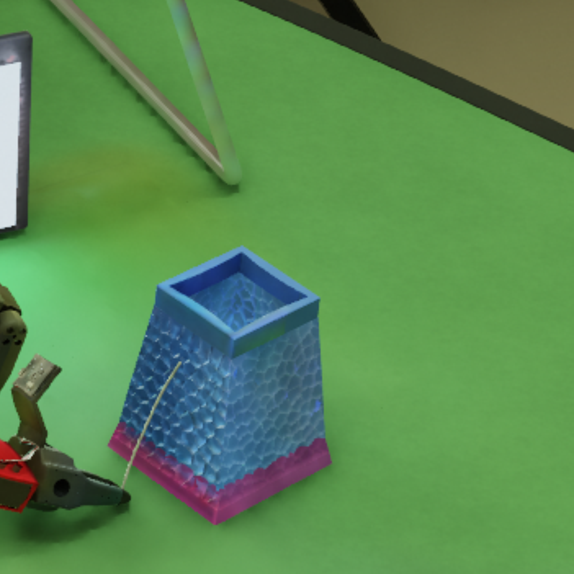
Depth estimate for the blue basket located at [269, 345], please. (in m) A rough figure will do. 2.7m
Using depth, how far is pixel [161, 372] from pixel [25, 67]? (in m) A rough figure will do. 0.3m
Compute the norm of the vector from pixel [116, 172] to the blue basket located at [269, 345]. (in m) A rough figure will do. 0.5m
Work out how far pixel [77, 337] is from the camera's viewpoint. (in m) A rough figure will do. 2.9m
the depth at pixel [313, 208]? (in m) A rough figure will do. 3.1m
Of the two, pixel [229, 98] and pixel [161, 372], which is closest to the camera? pixel [161, 372]
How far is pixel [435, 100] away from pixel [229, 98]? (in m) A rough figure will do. 0.2m
